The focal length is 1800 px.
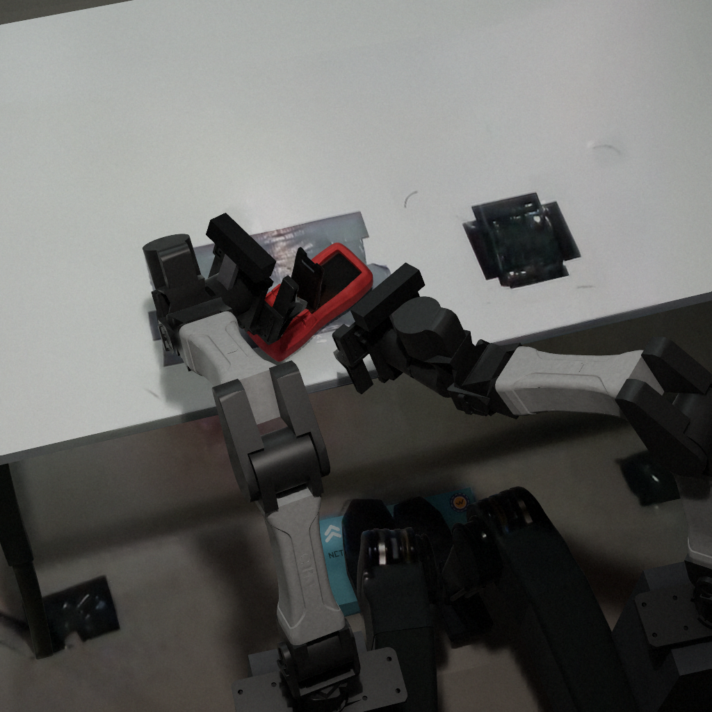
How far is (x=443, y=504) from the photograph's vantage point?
3043 millimetres

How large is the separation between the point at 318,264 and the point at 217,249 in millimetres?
142

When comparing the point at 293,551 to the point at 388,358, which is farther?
the point at 388,358

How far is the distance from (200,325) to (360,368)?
9.75 inches

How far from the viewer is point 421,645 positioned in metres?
2.398

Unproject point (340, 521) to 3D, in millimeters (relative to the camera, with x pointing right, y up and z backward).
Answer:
(-26, -277, -3016)

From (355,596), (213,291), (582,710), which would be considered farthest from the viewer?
(355,596)

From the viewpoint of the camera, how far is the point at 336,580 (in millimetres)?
2963

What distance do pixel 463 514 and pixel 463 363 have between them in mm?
1018

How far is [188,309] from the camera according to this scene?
6.726ft

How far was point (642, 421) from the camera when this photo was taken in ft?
6.122

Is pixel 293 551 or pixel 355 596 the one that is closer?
pixel 293 551

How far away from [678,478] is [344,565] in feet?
3.645

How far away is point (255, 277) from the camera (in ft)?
6.842

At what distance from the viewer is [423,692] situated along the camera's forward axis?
235.9 cm

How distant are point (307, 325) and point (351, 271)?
0.101m

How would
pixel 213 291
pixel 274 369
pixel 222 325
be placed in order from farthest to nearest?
1. pixel 213 291
2. pixel 222 325
3. pixel 274 369

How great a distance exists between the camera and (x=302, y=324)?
7.583 ft

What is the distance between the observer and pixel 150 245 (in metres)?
2.097

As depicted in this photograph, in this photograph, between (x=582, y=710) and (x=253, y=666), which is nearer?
(x=253, y=666)

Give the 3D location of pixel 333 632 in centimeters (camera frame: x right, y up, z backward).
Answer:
(-2.5, -30.7, -199.5)

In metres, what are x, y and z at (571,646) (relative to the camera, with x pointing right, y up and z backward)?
(0.289, -0.388, -2.404)

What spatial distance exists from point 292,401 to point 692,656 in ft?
2.148
